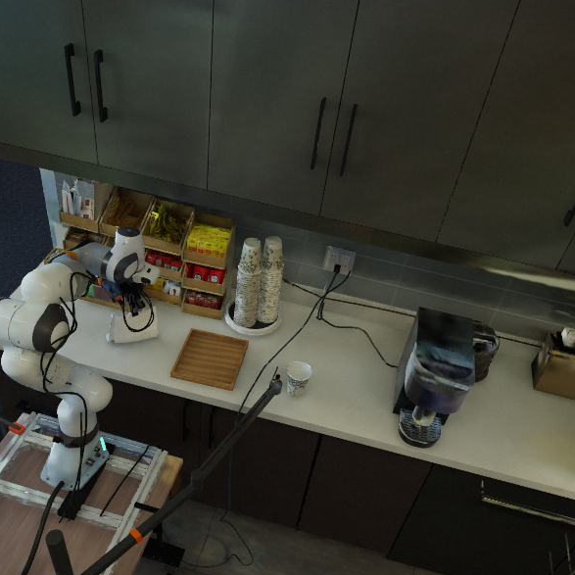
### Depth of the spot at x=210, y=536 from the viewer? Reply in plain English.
That's 2.6 meters.

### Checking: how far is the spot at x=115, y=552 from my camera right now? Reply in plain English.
About 1.4 meters.

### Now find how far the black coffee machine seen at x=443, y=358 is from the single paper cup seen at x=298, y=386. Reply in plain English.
0.5 meters or so.

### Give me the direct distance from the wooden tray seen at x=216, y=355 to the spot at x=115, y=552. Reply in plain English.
Somewhere around 0.9 meters.

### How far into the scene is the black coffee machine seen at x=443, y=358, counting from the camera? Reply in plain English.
1.9 meters or so.

